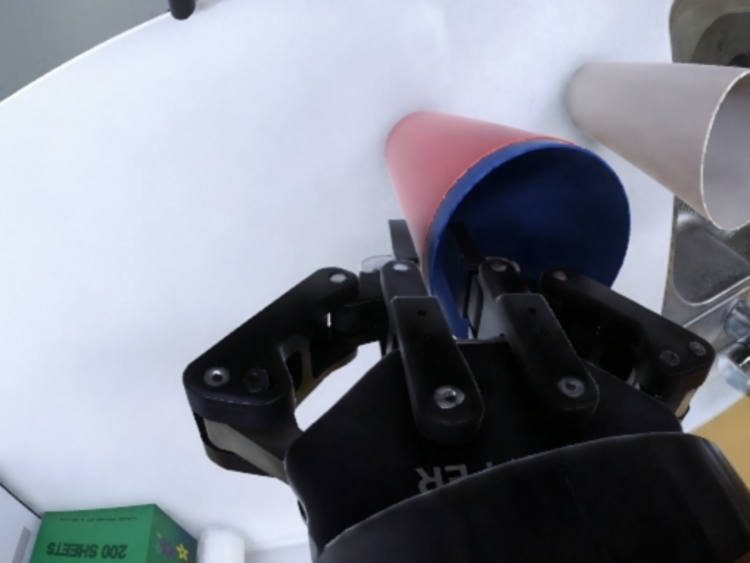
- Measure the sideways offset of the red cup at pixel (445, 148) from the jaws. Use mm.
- Right 12 millimeters.
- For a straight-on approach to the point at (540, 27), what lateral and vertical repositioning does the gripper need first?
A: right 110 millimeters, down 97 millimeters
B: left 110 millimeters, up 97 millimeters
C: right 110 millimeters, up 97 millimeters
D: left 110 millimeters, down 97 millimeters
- C
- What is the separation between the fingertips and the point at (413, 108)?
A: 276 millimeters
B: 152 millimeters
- B
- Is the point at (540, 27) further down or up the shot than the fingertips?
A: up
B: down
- A
